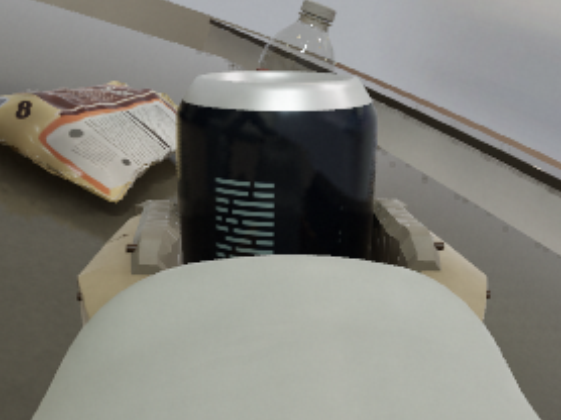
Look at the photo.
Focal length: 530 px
range to the chip bag at (142, 132) - 0.474 meters
sensor-to-surface at (295, 247) distance - 0.150 meters
the chip bag at (142, 132) to the surface at (210, 227) dist - 0.346 meters
dist the surface at (271, 136) to the surface at (176, 273) - 0.073 meters
